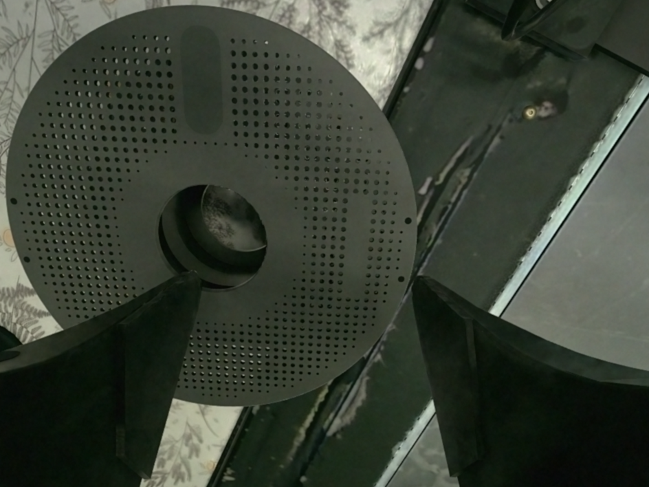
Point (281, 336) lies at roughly 20 cm from the camera.
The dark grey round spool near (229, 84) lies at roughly 16 cm from the camera.
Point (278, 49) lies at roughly 15 cm from the camera.
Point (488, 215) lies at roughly 24 cm from the camera.
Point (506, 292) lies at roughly 25 cm from the camera.
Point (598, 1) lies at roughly 19 cm from the camera.
